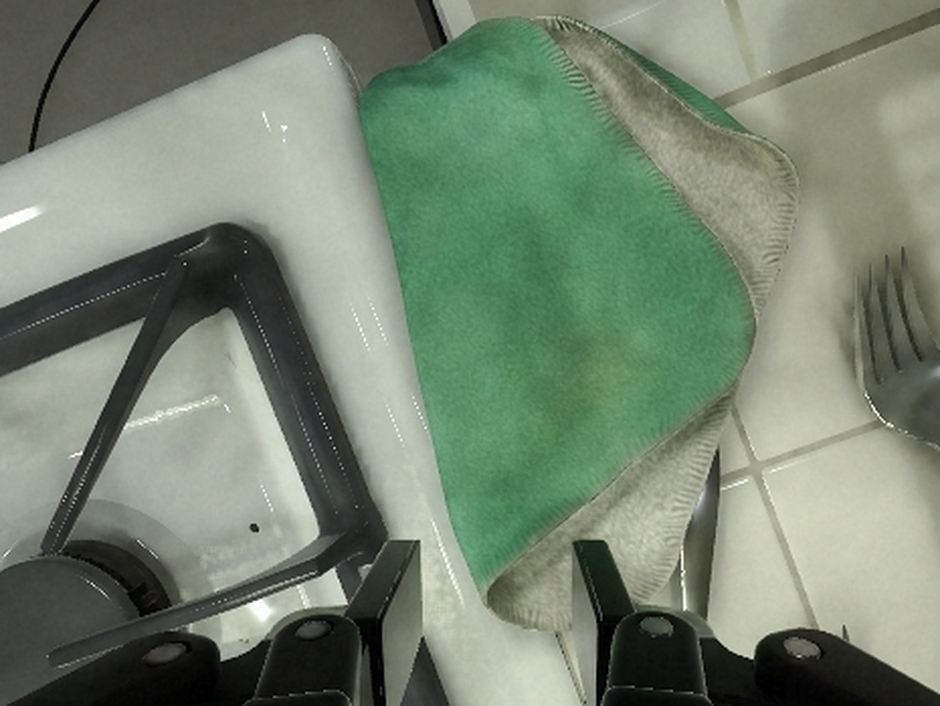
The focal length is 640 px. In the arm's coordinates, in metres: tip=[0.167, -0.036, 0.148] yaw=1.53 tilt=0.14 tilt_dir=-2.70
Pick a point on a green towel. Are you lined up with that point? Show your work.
Green towel: at (670, 235)
Going straight down, the gripper lands at: (513, 530)
Error right in the image ≈ 0.047 m
Error up in the image ≈ 0.088 m
Image right, in the arm's axes = (cos(yaw), sin(yaw)) = (cos(1.53), sin(1.53)) = (0.041, 0.999)
Image up, in the arm's axes = (-sin(yaw), cos(yaw)) = (-0.999, 0.041)
Move = error right * image right + error up * image up = 0.047 * (0.041, 0.999) + 0.088 * (-0.999, 0.041) = (-0.086, 0.051) m
New position = tip + move = (0.167, -0.036) + (-0.086, 0.051) = (0.081, 0.015) m
Length of the move = sqrt((-0.086)^2 + 0.051^2) = 0.100 m
Lined up (within 0.02 m)? 0.100 >= 0.02, so no
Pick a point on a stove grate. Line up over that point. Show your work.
Stove grate: at (217, 253)
Going straight down, the gripper lands at: (513, 530)
Error right in the image ≈ -0.095 m
Error up in the image ≈ 0.084 m
Image right, in the arm's axes = (cos(yaw), sin(yaw)) = (cos(1.53), sin(1.53)) = (0.041, 0.999)
Image up, in the arm's axes = (-sin(yaw), cos(yaw)) = (-0.999, 0.041)
Move = error right * image right + error up * image up = -0.095 * (0.041, 0.999) + 0.084 * (-0.999, 0.041) = (-0.088, -0.091) m
New position = tip + move = (0.167, -0.036) + (-0.088, -0.091) = (0.079, -0.127) m
Length of the move = sqrt((-0.088)^2 + (-0.091)^2) = 0.127 m
Lined up before moving (within 0.02 m)? 0.127 >= 0.02, so no
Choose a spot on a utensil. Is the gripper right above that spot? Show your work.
Utensil: at (698, 547)
Going straight down, the gripper lands at: (513, 530)
Error right in the image ≈ 0.057 m
Error up in the image ≈ -0.009 m
Image right, in the arm's axes = (cos(yaw), sin(yaw)) = (cos(1.53), sin(1.53)) = (0.041, 0.999)
Image up, in the arm's axes = (-sin(yaw), cos(yaw)) = (-0.999, 0.041)
Move = error right * image right + error up * image up = 0.057 * (0.041, 0.999) + (-0.009) * (-0.999, 0.041) = (0.011, 0.057) m
New position = tip + move = (0.167, -0.036) + (0.011, 0.057) = (0.178, 0.021) m
Length of the move = sqrt(0.011^2 + 0.057^2) = 0.058 m
Lined up (within 0.02 m)? 0.058 >= 0.02, so no
